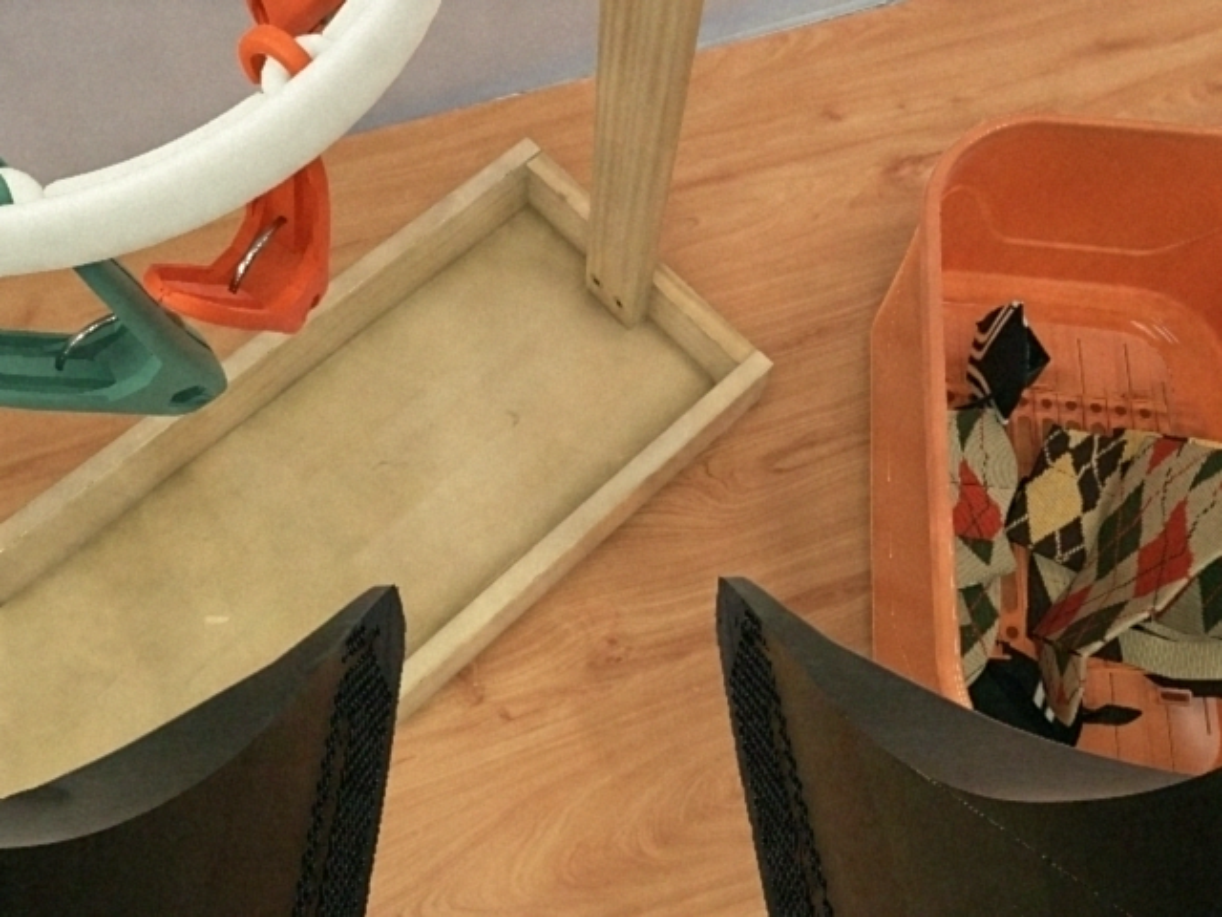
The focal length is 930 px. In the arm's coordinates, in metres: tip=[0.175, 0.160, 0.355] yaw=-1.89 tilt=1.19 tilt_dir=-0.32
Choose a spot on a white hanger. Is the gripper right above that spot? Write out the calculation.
White hanger: pixel (197, 170)
Going straight down, the gripper lands at: (575, 748)
Offset right in the image ~ -0.044 m
Offset up in the image ~ 0.047 m
Image right, in the arm's axes = (cos(yaw), sin(yaw)) = (cos(-1.89), sin(-1.89)) = (-0.314, -0.949)
Image up, in the arm's axes = (-sin(yaw), cos(yaw)) = (0.949, -0.314)
Move = offset right * image right + offset up * image up = -0.044 * (-0.314, -0.949) + 0.047 * (0.949, -0.314) = (0.058, 0.027) m
New position = tip + move = (0.175, 0.160) + (0.058, 0.027) = (0.233, 0.187) m
Distance to move = sqrt(0.058**2 + 0.027**2) = 0.064 m
Lined up (within 0.02 m)? 0.064 >= 0.02, so no
